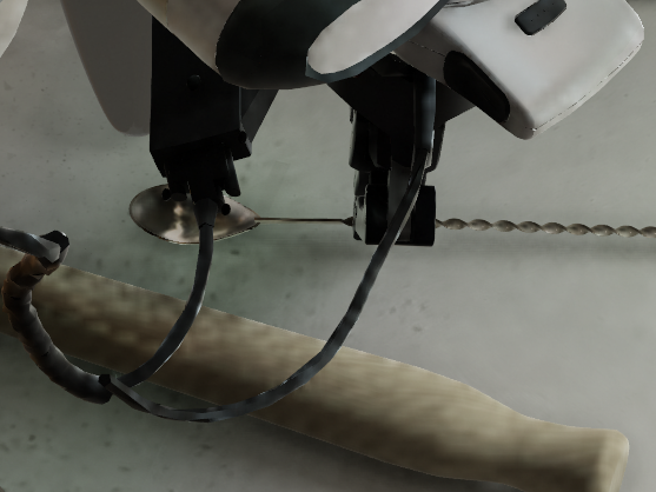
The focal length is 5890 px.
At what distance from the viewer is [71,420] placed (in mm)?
2314

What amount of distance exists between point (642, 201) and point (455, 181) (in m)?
0.076

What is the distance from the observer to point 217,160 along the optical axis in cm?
215.7

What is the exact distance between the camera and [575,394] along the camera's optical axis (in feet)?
7.636

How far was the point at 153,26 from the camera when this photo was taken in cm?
219.1

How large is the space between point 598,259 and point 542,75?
22.7cm

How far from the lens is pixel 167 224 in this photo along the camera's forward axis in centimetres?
235.3

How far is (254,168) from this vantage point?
94.25 inches

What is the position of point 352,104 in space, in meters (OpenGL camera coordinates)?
(0.009, 0.054, -2.234)

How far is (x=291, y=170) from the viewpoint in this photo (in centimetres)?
239.4

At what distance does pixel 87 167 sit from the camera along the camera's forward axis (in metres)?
2.392

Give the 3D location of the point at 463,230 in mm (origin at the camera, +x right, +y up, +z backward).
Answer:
(55, 6, -2377)
